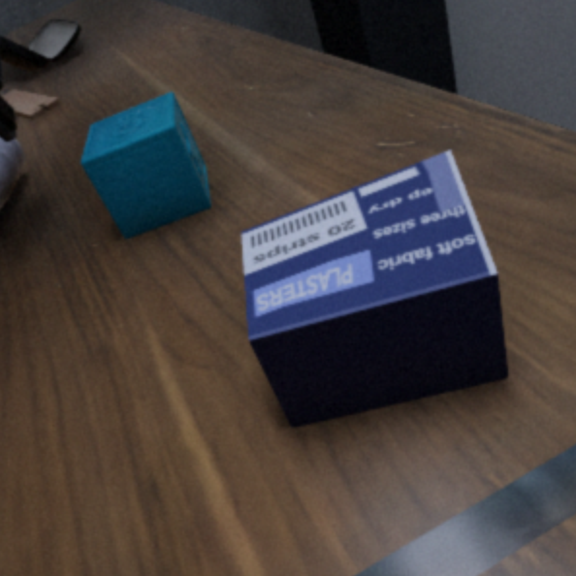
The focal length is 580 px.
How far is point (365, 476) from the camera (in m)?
0.176
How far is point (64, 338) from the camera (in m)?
0.287
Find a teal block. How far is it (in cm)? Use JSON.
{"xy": [148, 192], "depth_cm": 32.2}
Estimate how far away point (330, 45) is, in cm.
93.7
